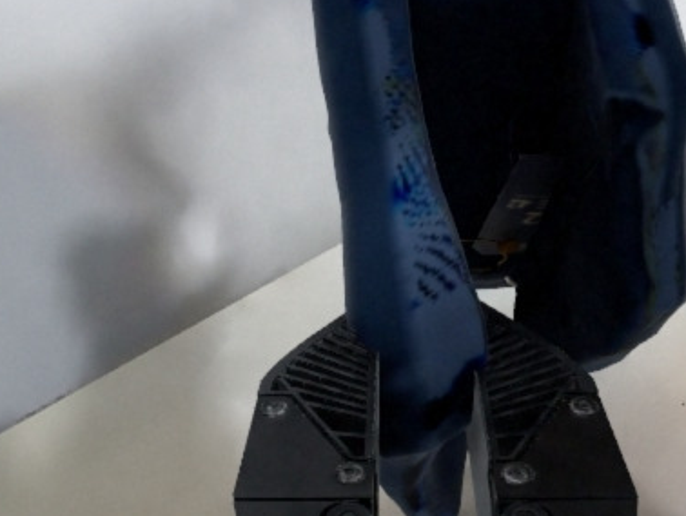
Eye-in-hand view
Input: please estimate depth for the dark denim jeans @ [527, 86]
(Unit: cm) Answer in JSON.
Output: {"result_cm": 27.1}
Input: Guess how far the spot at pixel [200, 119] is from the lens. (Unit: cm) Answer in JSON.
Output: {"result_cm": 47.5}
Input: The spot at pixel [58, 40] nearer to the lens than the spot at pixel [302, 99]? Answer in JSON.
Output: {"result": true}
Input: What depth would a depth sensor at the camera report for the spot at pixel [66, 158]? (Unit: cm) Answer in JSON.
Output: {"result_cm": 43.7}
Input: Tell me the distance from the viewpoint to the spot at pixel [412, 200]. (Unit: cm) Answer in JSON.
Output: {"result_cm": 18.2}
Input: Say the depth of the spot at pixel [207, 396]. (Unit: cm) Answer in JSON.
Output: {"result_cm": 47.2}
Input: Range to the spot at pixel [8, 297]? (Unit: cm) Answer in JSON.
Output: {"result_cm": 45.7}
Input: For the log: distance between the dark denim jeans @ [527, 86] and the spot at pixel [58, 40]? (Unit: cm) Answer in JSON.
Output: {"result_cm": 26.0}
